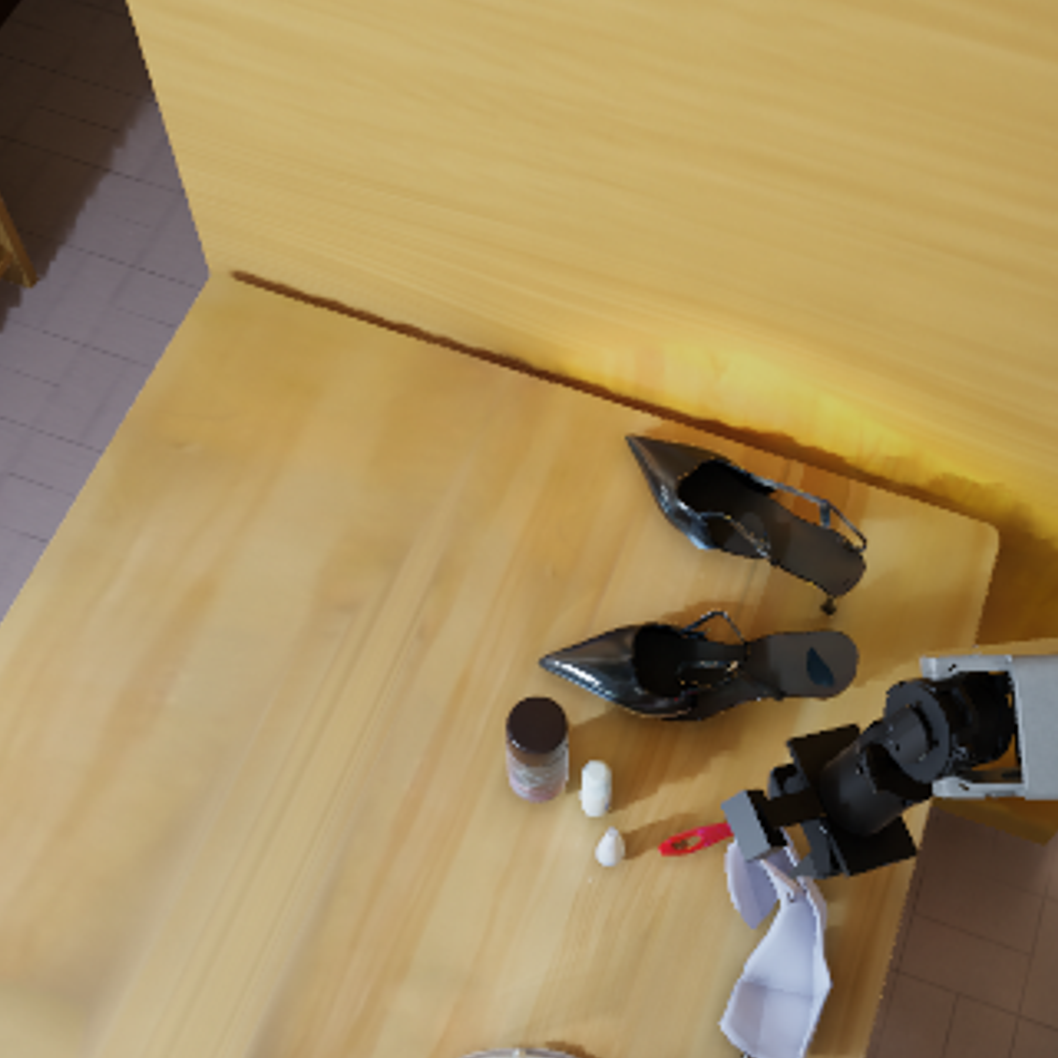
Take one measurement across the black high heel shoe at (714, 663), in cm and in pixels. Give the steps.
Actual span ≈ 23.7 cm
Edges: (575, 687), (852, 641)
Span in pixels = √((852 − 575)² + (687 − 641)²) = 281 px
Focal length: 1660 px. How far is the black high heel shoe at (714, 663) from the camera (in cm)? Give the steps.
Depth = focal length × actual span ÷ span in pixels = 1660 × 23.7 ÷ 281 = 140.0 cm
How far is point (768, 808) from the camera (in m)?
1.111
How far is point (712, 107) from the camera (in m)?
1.205
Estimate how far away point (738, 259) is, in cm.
134.4
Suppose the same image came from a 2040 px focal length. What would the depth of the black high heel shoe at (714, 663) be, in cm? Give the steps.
Depth = focal length × actual span ÷ span in pixels = 2040 × 23.7 ÷ 281 = 172.1 cm
